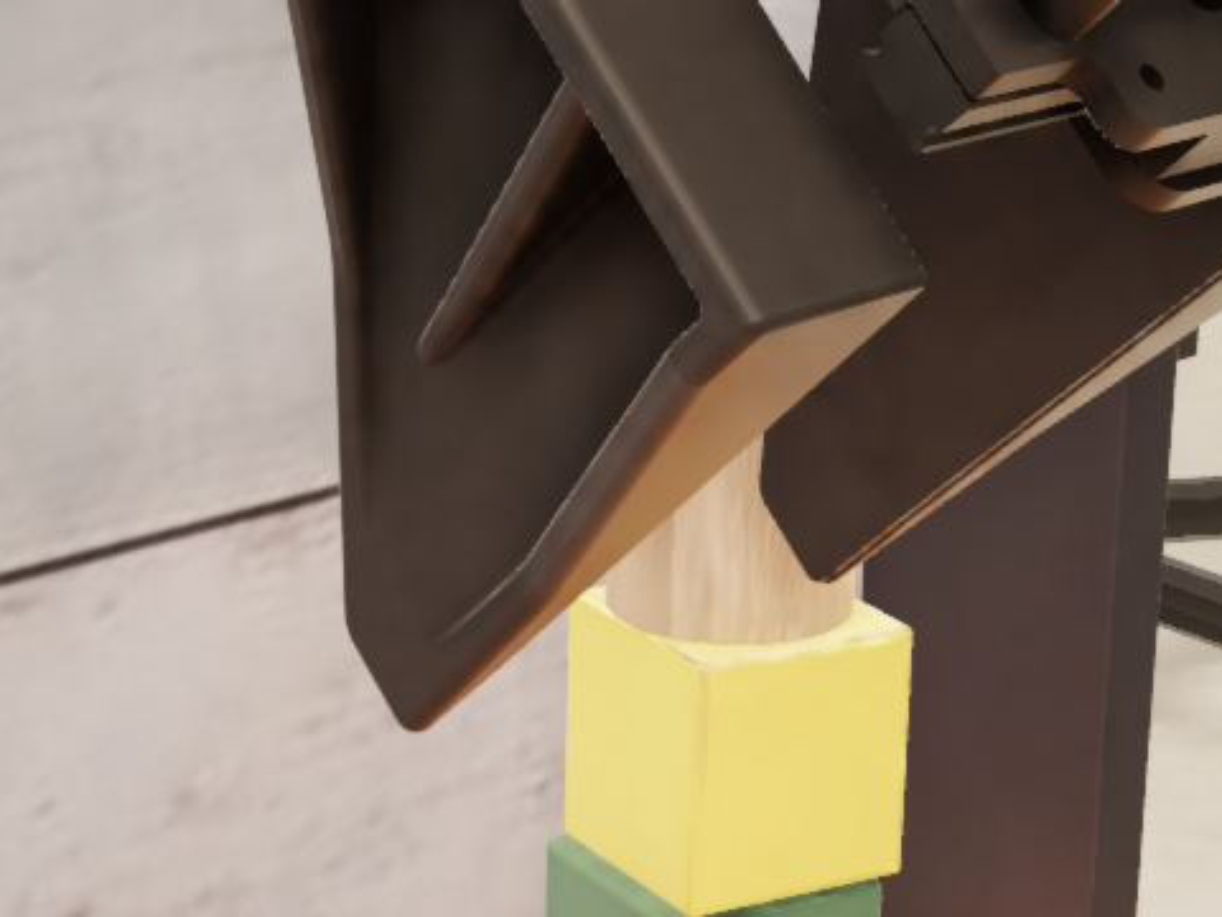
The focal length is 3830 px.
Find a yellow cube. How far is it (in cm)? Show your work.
Location: (810, 788)
Endpoints: (565, 747), (906, 764)
Apparent size = sqrt((906 - 565)^2 + (764 - 747)^2) = 341 px
Real size ≈ 3.9 cm
Distance = focal length * real size / apparent size = 3830 * 3.9 / 341 = 43.8 cm
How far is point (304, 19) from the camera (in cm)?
31.2
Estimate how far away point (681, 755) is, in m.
0.418
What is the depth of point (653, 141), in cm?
27.8
